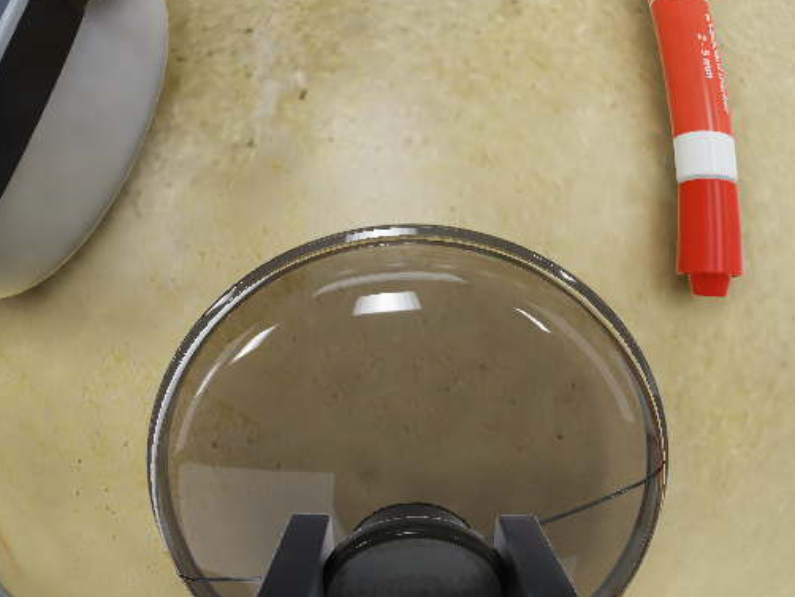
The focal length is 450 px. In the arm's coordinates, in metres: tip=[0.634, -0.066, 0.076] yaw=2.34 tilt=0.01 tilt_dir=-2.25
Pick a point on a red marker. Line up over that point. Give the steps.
Red marker: at (697, 76)
Going straight down, the gripper lands at: (409, 488)
Offset right in the picture: about 0.071 m
Offset up in the picture: about 0.105 m
Picture right, in the arm's axes = (cos(yaw), sin(yaw)) = (cos(2.34), sin(2.34)) = (-0.696, 0.718)
Picture up, in the arm's axes = (-sin(yaw), cos(yaw)) = (-0.718, -0.696)
Move = offset right * picture right + offset up * picture up = 0.071 * (-0.696, 0.718) + 0.105 * (-0.718, -0.696) = (-0.125, -0.022) m
New position = tip + move = (0.634, -0.066) + (-0.125, -0.022) = (0.509, -0.088) m
Length of the move = sqrt((-0.125)^2 + (-0.022)^2) = 0.127 m
Lined up to begin with (within 0.02 m)? 0.127 >= 0.02, so no
